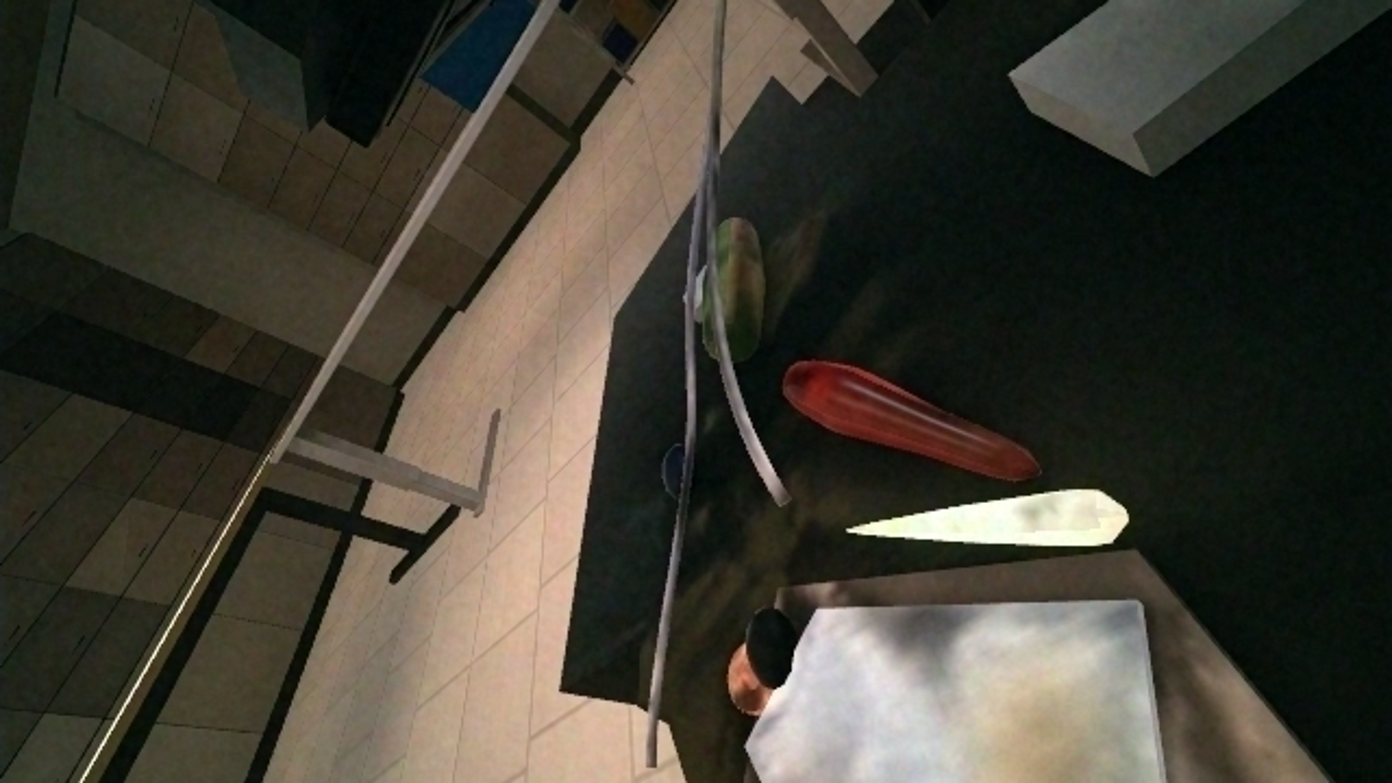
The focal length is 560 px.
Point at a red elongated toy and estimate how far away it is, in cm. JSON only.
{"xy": [823, 403], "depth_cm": 29.9}
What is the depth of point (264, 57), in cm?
7.2
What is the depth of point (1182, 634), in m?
0.168
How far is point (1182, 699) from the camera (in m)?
0.162
